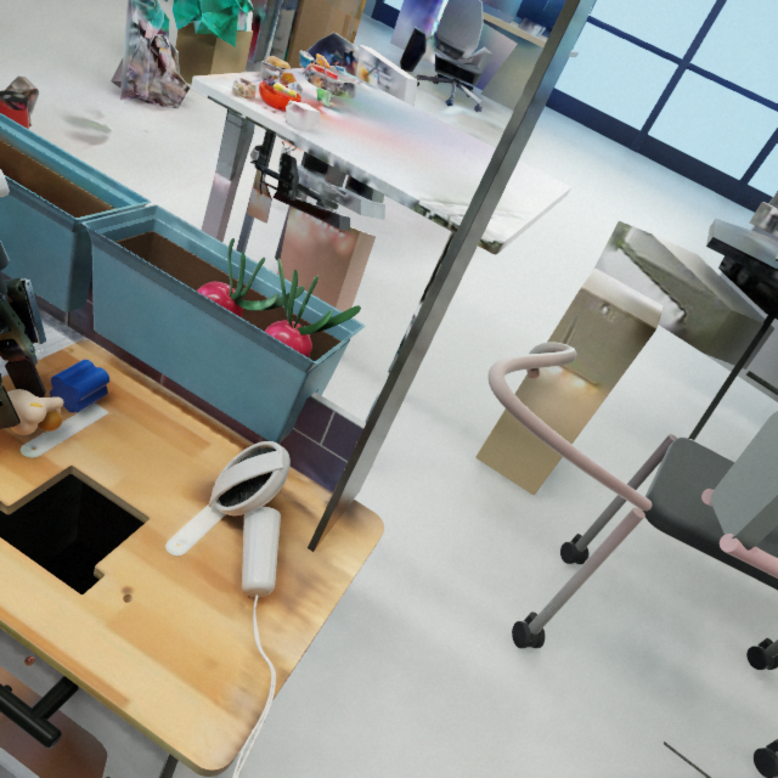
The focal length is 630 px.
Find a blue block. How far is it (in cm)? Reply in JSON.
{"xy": [89, 382], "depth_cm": 61.2}
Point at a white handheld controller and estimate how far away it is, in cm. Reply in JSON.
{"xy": [260, 478], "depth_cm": 56.3}
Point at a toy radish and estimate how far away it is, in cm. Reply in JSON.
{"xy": [288, 332], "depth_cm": 57.6}
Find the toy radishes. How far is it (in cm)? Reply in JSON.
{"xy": [213, 291], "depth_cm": 59.0}
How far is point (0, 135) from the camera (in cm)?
69.0
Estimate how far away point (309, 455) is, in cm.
65.2
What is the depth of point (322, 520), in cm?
57.5
